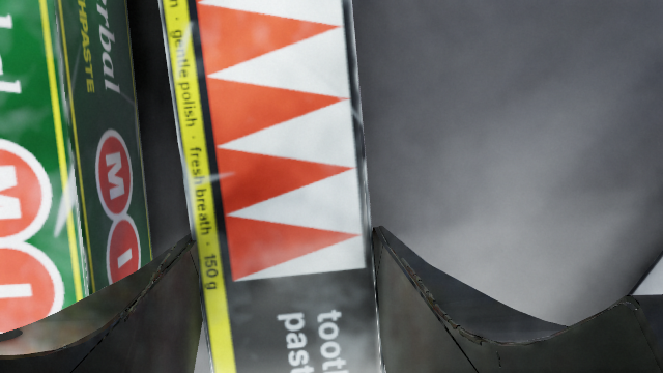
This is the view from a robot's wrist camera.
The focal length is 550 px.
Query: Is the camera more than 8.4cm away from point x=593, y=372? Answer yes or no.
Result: no
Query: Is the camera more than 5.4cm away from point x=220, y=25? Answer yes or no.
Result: yes
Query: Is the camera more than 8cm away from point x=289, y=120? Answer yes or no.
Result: yes
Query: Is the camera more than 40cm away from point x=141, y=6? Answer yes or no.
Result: no
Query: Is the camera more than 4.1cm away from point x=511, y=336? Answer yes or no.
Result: yes
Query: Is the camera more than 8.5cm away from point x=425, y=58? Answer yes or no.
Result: yes
